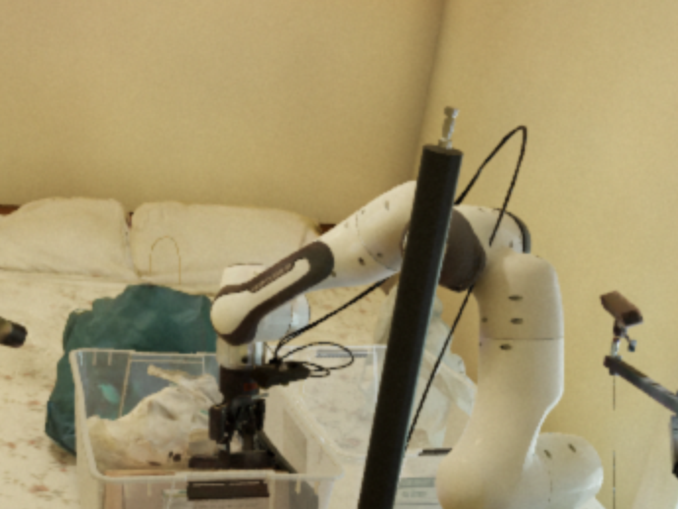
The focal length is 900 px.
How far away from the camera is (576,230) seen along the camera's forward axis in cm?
242.8

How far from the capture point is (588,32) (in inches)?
97.41

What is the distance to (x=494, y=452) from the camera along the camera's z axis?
114.9 centimetres

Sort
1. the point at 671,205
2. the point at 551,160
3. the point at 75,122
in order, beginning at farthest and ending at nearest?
the point at 75,122 → the point at 551,160 → the point at 671,205

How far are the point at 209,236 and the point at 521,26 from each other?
1184mm

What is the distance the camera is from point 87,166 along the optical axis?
3263mm

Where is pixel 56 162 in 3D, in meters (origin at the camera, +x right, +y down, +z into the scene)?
(-1.029, -0.336, 3.223)

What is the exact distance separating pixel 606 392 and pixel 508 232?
1.112 metres

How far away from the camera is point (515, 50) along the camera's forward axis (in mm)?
2882

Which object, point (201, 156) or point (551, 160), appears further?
point (201, 156)

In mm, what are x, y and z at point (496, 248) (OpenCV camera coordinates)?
(208, -7, 1217)

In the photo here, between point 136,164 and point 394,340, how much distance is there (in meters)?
2.615

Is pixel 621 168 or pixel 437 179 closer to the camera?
pixel 437 179

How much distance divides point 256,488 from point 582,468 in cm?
45.8

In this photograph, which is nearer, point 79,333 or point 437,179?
point 437,179

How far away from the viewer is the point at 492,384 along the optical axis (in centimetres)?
118.6

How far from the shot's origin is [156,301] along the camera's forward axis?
180.1 centimetres

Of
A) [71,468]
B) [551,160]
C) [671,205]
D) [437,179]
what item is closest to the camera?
[437,179]

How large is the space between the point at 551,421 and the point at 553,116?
2.794ft

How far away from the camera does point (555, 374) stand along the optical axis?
1.180 meters

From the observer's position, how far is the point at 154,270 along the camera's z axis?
112.84 inches

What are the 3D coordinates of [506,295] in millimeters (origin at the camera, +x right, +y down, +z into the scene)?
(215, 54, 1179)

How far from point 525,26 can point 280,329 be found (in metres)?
1.717
